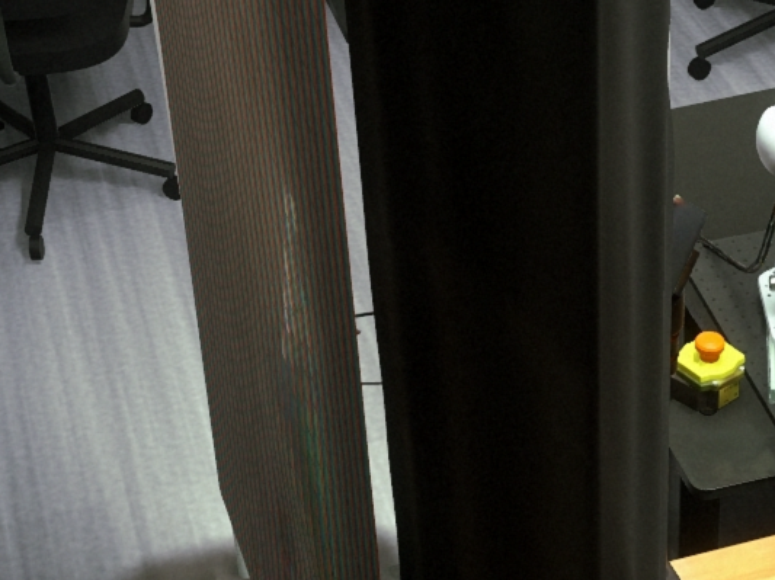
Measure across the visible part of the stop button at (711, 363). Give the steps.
Physical span ≈ 10.7 cm
Edges: (696, 411), (721, 337)
Span in the image = sqrt((721 - 696)^2 + (411 - 337)^2) = 78 px
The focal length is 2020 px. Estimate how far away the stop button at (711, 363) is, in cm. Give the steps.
Distance = focal length * physical span / span in the image = 2020 * 10.7 / 78 = 277.1 cm
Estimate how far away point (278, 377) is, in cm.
256.0
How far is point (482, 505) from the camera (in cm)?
213.6
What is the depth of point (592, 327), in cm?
174.7
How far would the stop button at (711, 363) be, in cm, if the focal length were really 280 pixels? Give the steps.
Distance = focal length * physical span / span in the image = 280 * 10.7 / 78 = 38.4 cm
